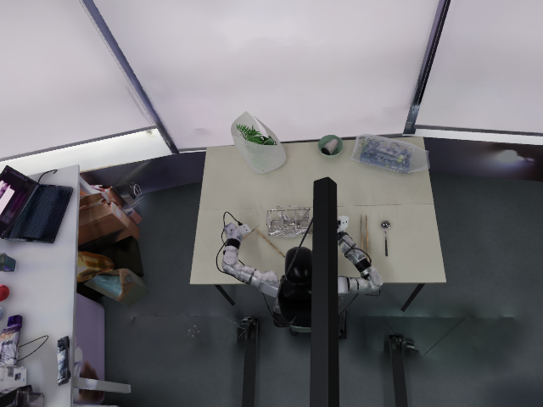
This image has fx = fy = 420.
the clear plastic bag at (382, 147) distance from viewpoint: 2.1 m
the spot at pixel (48, 337) distance from viewpoint: 2.0 m
depth reading for the green bowl at (321, 141): 2.3 m
range to the silver wire basket at (284, 231): 2.1 m
camera-to-laptop at (30, 223) distance: 2.3 m
farther target (the spot at pixel (507, 195), the bagged potted plant at (264, 159)): The spot at pixel (507, 195)
